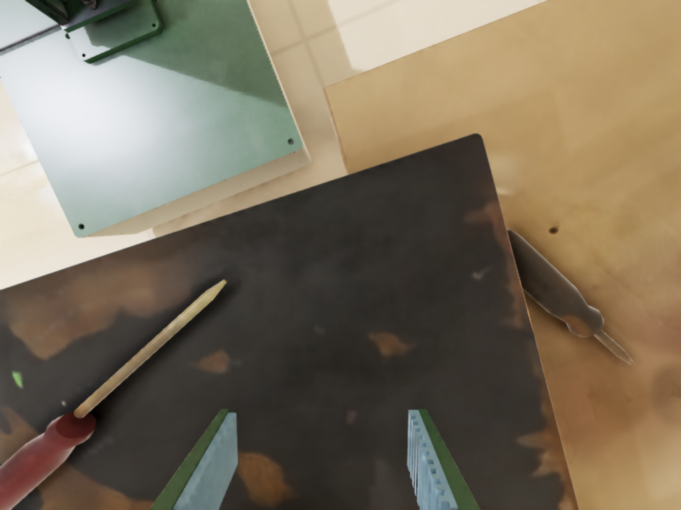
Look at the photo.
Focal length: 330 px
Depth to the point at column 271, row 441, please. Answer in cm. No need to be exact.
20 centimetres
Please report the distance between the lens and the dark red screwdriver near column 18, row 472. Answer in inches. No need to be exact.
7 inches
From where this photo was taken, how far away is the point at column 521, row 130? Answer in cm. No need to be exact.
21 centimetres
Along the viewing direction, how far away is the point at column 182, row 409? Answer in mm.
196 millimetres
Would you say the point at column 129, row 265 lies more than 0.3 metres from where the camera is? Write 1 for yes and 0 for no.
0
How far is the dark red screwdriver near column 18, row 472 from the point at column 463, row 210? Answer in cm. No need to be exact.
27 centimetres
